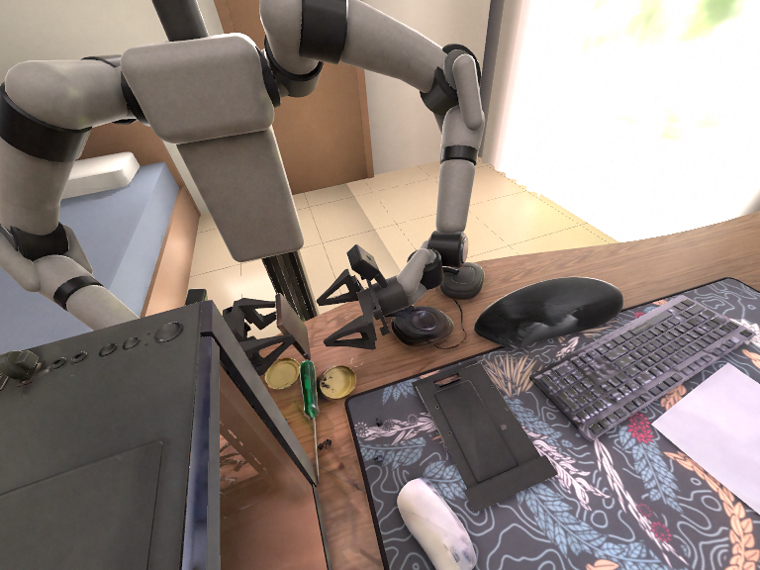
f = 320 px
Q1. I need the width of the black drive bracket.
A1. The black drive bracket: about 0.132 m.

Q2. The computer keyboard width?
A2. Probably around 0.146 m.

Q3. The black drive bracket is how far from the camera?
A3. About 0.538 m.

